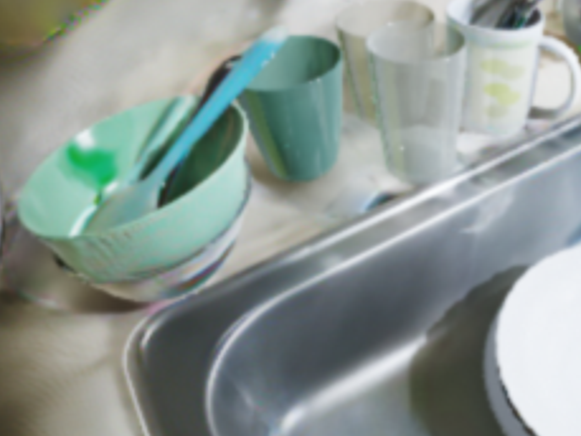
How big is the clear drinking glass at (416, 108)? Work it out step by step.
Physical span ≈ 12.4 cm
Opposite edges: (416, 20), (416, 184)
Span in pixels = 184 − 20 = 164 px
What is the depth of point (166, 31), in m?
0.409
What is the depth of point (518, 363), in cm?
36.2
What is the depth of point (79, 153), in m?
0.352
